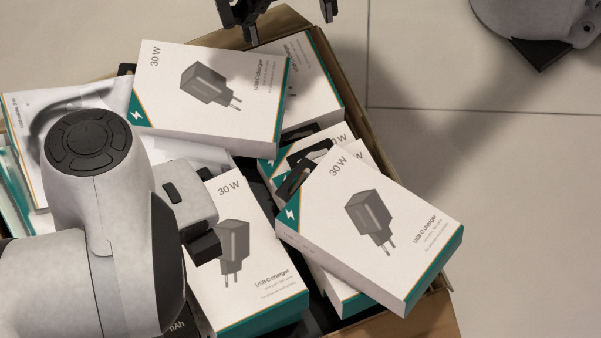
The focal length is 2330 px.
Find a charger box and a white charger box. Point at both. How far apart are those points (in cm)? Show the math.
Charger box: at (245, 105), depth: about 228.6 cm
White charger box: at (360, 215), depth: about 219.1 cm
Difference in the image plane: about 15.3 cm
Depth difference = 228.6 - 219.1 = 9.5 cm
Distance = sqrt(difference in the image plane^2 + depth difference^2) = sqrt(15.3^2 + 9.5^2) = 18.0 cm
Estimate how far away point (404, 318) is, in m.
2.263
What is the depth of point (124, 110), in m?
2.294
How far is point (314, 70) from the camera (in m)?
2.348
